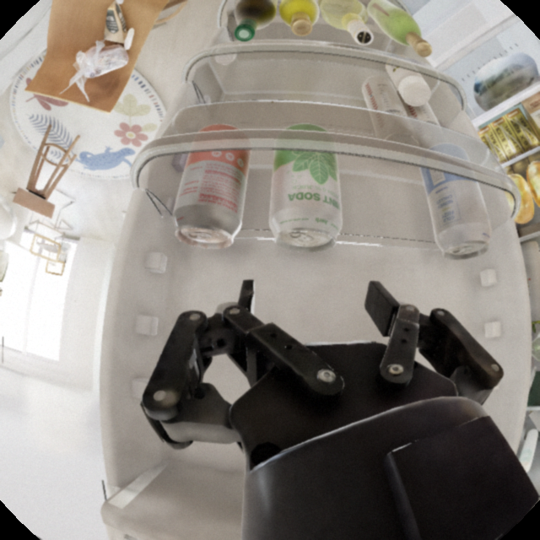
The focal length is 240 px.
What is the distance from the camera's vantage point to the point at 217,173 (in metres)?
0.198

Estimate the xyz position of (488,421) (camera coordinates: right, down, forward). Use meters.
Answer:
(0.041, 0.029, 0.026)

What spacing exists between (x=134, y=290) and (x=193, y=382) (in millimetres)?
149

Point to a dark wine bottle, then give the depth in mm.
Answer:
[245,12], 224 mm

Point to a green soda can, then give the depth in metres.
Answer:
[319,223], 0.186 metres

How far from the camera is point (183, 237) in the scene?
0.225 m

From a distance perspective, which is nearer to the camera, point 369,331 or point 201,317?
point 201,317

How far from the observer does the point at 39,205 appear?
110.8 centimetres

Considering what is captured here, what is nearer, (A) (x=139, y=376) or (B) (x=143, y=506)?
(B) (x=143, y=506)

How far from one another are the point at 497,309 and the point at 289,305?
0.820ft

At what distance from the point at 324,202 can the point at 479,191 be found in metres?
0.171

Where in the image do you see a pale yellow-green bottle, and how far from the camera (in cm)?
(344, 17), 22.1 cm

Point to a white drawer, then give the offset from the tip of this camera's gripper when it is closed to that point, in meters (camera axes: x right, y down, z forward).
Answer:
(442, 54), offset (0.491, -0.661, 0.222)

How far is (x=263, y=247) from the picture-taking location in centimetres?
27.5

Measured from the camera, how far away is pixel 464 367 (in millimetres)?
78

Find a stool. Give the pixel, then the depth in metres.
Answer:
[46, 207], 1.168 metres

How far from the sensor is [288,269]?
0.267m

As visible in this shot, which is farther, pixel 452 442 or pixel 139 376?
pixel 139 376

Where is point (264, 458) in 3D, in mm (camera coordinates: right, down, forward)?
(-1, 49, 50)

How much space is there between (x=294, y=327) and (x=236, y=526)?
203 mm

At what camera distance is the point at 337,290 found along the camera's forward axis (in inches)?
10.14

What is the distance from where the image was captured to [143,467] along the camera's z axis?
0.169 meters
